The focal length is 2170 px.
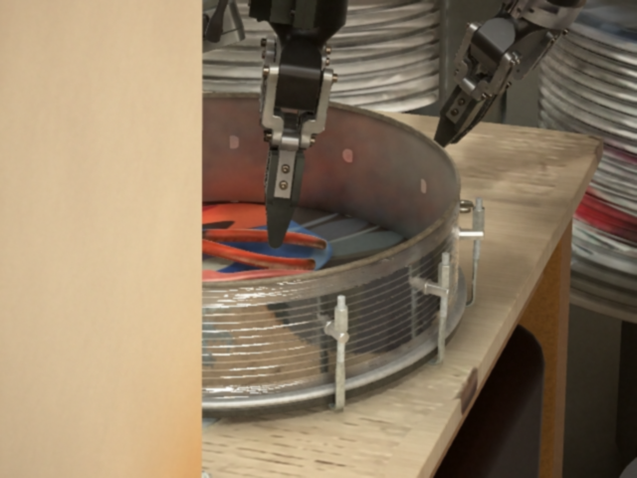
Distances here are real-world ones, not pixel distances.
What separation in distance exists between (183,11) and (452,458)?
849mm

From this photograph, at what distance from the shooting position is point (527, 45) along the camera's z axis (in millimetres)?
1480

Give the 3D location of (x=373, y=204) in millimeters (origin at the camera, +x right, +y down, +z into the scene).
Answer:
(39, -24, 1521)

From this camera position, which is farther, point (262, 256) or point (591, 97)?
point (591, 97)

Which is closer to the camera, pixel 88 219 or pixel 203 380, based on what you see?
pixel 88 219

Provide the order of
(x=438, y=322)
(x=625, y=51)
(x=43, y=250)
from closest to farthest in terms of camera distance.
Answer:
(x=43, y=250)
(x=438, y=322)
(x=625, y=51)

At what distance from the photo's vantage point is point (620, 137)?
1.797 meters

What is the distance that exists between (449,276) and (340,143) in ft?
0.766

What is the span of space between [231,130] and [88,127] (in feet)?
3.204

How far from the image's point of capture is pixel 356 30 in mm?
1848

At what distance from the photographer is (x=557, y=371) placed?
1.677 meters

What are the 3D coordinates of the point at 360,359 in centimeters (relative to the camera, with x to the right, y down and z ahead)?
(2.5, 7.2, 130.0)

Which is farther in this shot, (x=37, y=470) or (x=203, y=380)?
(x=203, y=380)

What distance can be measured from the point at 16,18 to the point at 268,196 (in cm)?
76.6

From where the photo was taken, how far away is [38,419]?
0.569 meters

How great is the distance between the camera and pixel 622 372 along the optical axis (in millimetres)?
2113

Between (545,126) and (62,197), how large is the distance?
4.455ft

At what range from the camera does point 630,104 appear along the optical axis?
1781 millimetres

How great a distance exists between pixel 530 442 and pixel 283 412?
0.352 m

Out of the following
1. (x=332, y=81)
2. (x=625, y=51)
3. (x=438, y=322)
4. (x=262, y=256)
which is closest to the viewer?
(x=332, y=81)

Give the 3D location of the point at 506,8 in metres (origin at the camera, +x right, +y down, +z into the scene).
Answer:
(0.125, -0.153, 1.444)

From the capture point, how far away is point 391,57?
1.874 metres

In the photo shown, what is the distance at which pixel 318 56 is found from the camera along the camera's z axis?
4.055 feet
